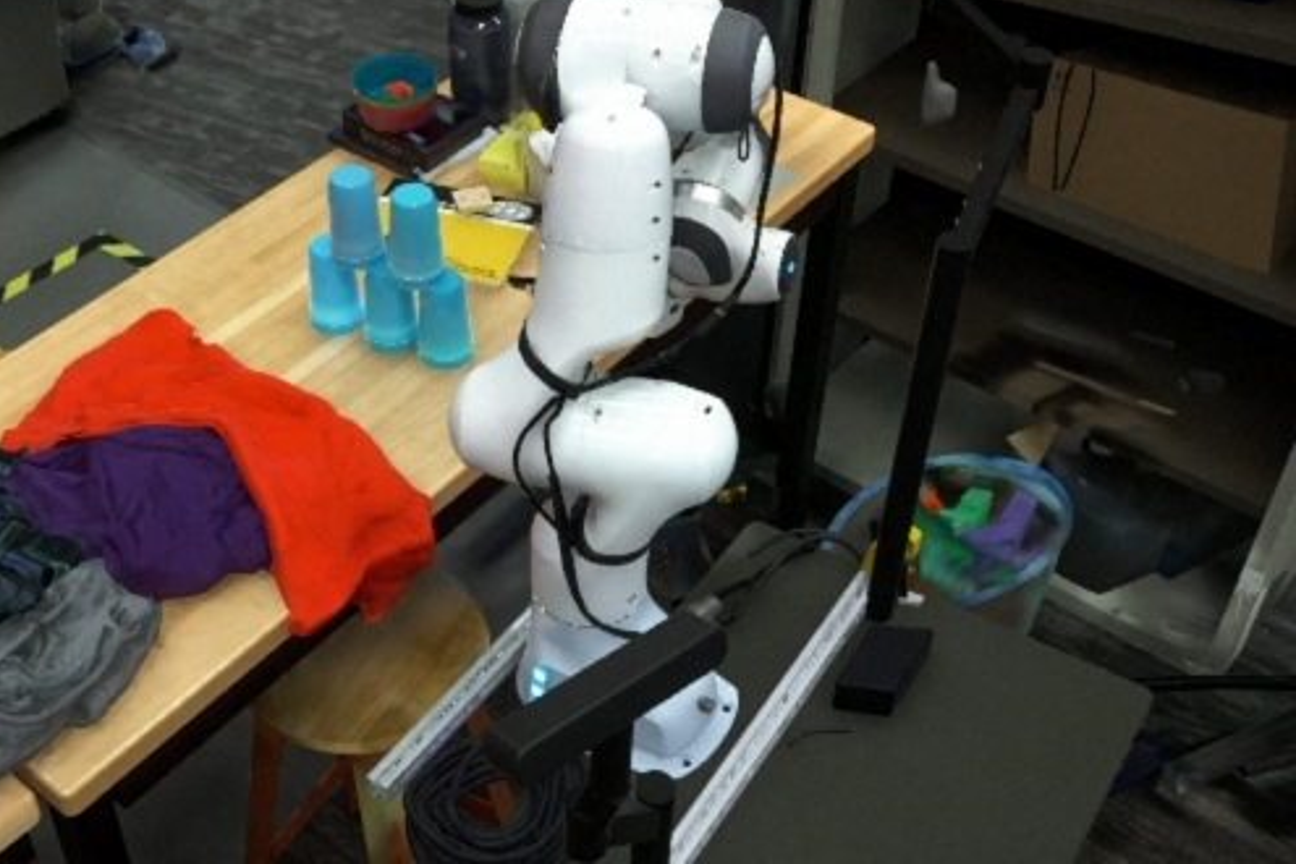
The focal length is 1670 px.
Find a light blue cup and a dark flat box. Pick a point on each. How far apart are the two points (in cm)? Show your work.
Light blue cup: at (417, 221), depth ≈ 198.2 cm
Dark flat box: at (422, 153), depth ≈ 238.4 cm
Gap across the image ≈ 13.8 cm
Depth gap = 238.4 - 198.2 = 40.2 cm
Total distance = sqrt(gap across the image^2 + depth gap^2) = sqrt(13.8^2 + 40.2^2) = 42.5 cm
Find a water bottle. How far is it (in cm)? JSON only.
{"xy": [477, 79], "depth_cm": 245.2}
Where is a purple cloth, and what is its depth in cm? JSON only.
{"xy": [176, 524], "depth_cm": 181.9}
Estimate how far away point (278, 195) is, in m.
2.41
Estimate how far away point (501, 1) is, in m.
2.40
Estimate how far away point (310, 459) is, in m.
1.95
